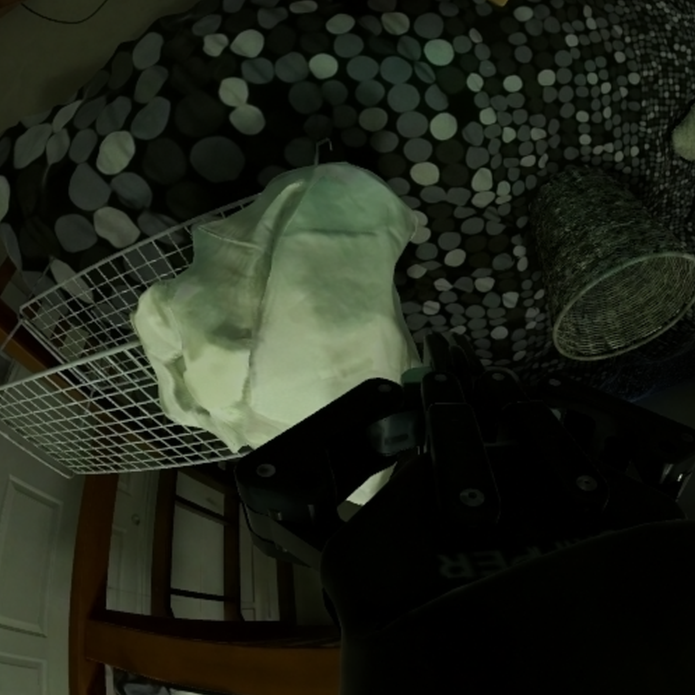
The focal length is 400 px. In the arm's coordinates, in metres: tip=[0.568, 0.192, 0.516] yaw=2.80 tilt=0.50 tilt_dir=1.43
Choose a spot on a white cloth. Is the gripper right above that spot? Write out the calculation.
White cloth: at (273, 274)
Going straight down, the gripper lands at: (352, 74)
Error right in the picture: about -0.086 m
Error up in the picture: about -0.048 m
Picture right, in the arm's axes = (cos(yaw), sin(yaw)) = (cos(2.80), sin(2.80)) = (-0.942, 0.335)
Picture up, in the arm's axes = (-sin(yaw), cos(yaw)) = (-0.335, -0.942)
Move = error right * picture right + error up * picture up = -0.086 * (-0.942, 0.335) + (-0.048) * (-0.335, -0.942) = (0.097, 0.016) m
New position = tip + move = (0.568, 0.192) + (0.097, 0.016) = (0.665, 0.208) m
Length of the move = sqrt(0.097^2 + 0.016^2) = 0.098 m
Lined up (within 0.02 m)? 0.098 >= 0.02, so no
